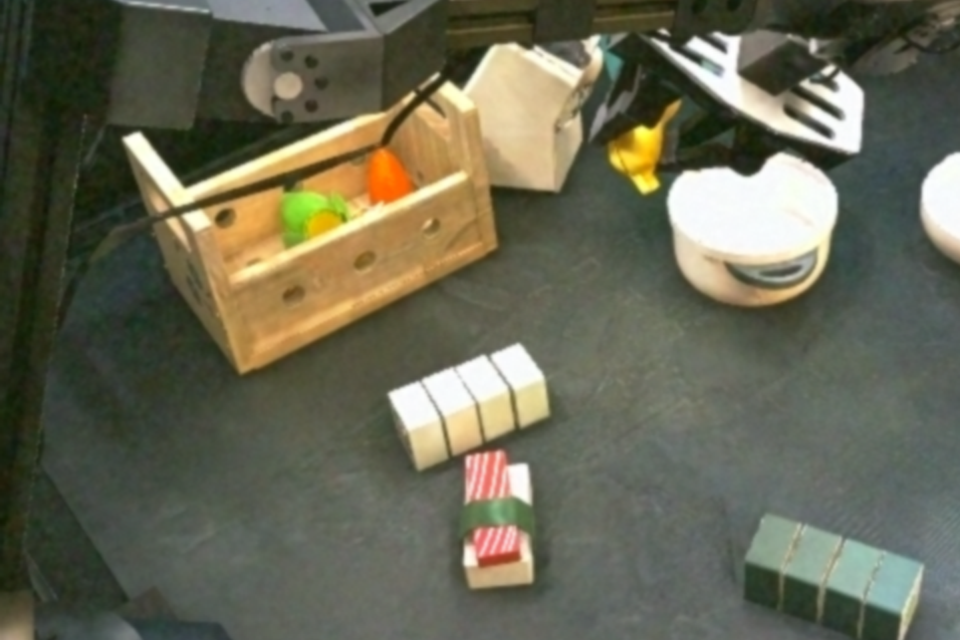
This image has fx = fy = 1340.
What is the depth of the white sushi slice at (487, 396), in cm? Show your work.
True size ≈ 5.1 cm
Edge pixels: (473, 359), (503, 434)
Size in the image = √((503 − 473)² + (434 − 359)²) = 81 px
Depth = focal length × true size / size in the image = 1340 × 5.1 / 81 = 84.4 cm
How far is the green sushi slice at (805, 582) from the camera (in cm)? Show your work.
True size ≈ 5.0 cm
Edge pixels: (795, 617), (822, 529)
Size in the image = √((822 − 795)² + (617 − 529)²) = 92 px
Depth = focal length × true size / size in the image = 1340 × 5.0 / 92 = 72.8 cm
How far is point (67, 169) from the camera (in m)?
0.431
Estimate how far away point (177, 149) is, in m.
1.012
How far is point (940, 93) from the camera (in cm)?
109.1
